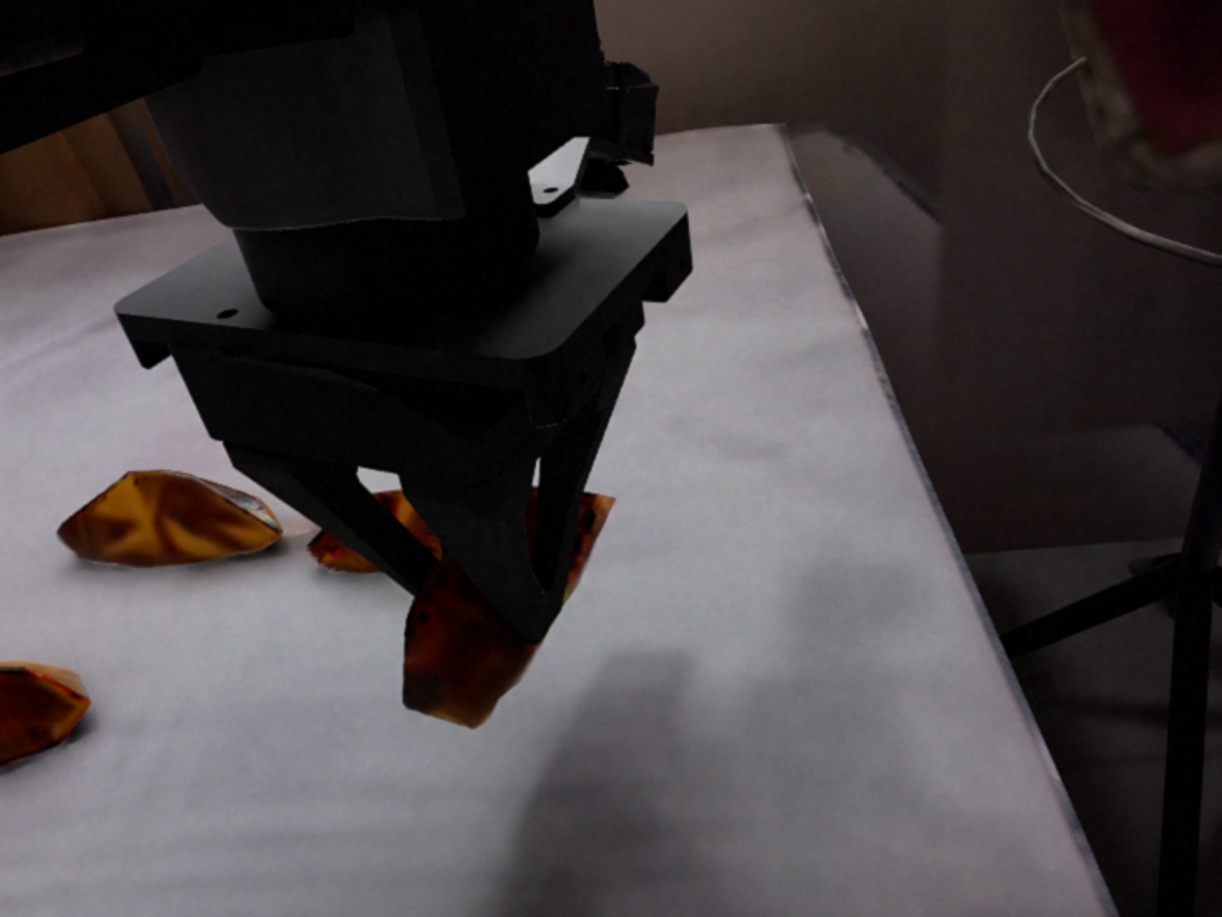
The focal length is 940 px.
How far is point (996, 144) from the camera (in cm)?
76.8
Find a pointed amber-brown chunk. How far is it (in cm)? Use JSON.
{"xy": [143, 521], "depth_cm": 36.7}
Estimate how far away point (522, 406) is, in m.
0.17
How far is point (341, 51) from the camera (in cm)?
13.2
